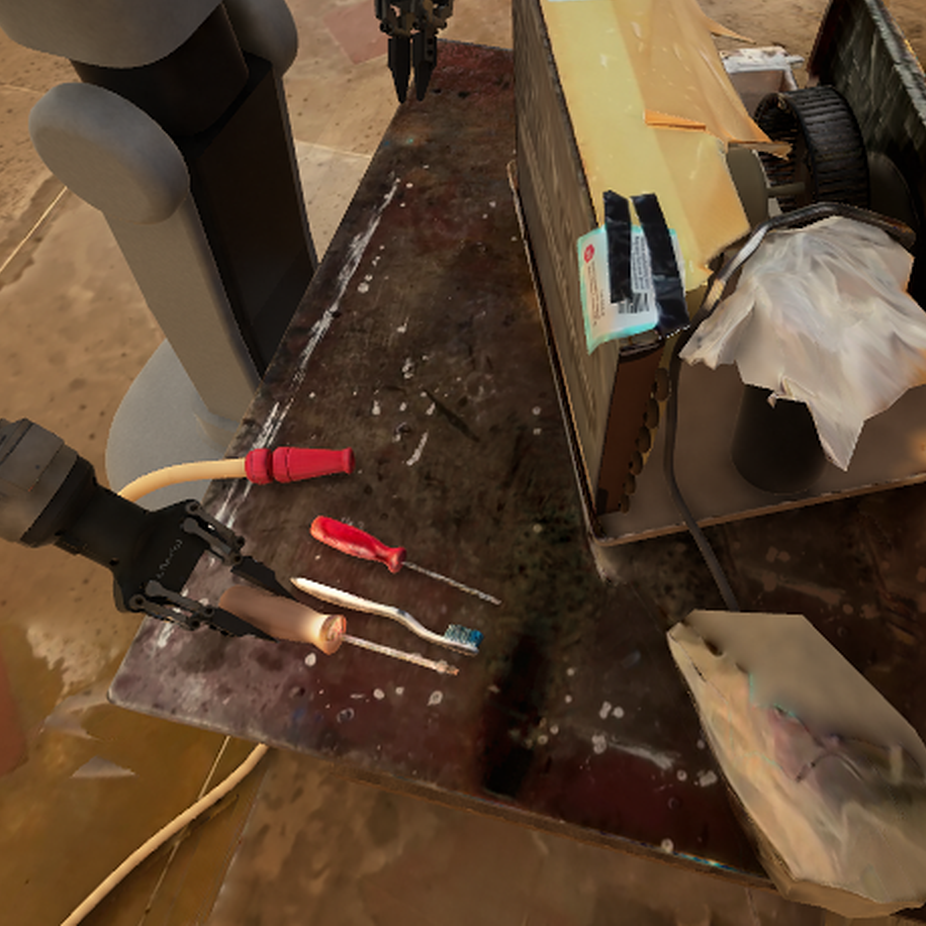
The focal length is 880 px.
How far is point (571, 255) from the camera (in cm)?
67.7
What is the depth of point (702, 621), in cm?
72.7
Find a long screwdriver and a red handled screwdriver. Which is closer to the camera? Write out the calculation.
Long screwdriver: at (255, 611), depth: about 70.1 cm
Red handled screwdriver: at (340, 540), depth: about 79.1 cm
Comparison: 70.1 < 79.1
Answer: long screwdriver
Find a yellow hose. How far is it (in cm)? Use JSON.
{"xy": [245, 767], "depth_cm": 141.1}
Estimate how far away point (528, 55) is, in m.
0.73
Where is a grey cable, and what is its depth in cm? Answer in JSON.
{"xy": [672, 486], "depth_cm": 75.0}
